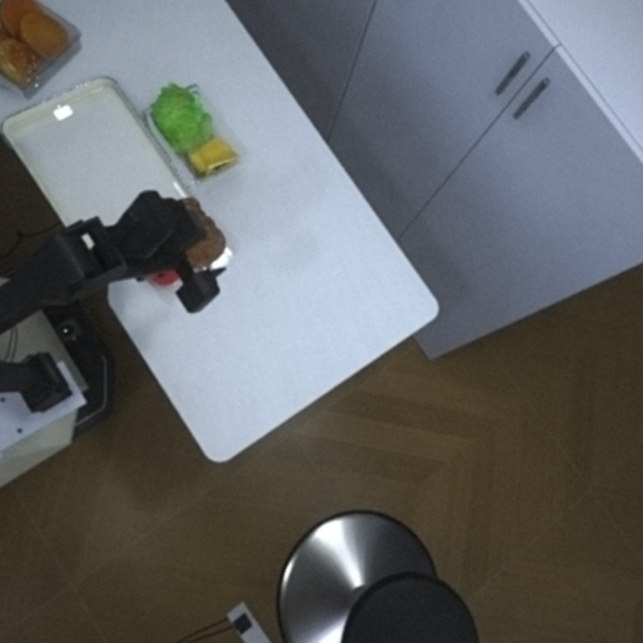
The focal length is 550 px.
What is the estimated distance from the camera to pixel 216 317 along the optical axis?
1.15 m

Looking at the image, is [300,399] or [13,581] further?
[13,581]

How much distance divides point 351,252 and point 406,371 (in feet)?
3.05

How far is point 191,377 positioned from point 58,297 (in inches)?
18.95

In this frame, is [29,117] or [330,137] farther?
[330,137]

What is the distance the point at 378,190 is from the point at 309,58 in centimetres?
43.5

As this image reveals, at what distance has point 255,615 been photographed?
178.4 centimetres

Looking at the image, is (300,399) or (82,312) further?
(82,312)

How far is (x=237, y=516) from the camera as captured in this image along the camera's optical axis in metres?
1.84

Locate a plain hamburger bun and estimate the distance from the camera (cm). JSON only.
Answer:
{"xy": [11, 19], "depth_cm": 116.2}

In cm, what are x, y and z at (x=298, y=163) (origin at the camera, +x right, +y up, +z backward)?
(-5.2, 36.4, -126.9)

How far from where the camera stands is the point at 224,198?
3.993 feet

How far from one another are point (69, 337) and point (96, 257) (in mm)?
1138

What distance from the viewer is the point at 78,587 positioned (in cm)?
171.7

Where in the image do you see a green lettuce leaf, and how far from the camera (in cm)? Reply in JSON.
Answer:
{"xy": [179, 104], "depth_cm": 117.1}

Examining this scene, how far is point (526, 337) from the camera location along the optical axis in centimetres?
219.0

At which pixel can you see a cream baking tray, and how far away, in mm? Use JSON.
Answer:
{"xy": [35, 121], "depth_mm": 1180}

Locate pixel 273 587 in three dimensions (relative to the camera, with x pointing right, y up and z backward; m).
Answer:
(-0.157, -0.875, -1.813)

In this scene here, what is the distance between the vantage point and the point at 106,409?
1.75 meters

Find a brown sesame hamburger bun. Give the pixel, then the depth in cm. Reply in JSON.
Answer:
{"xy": [21, 65], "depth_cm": 114.4}

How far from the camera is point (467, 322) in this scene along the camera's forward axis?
169.0 cm
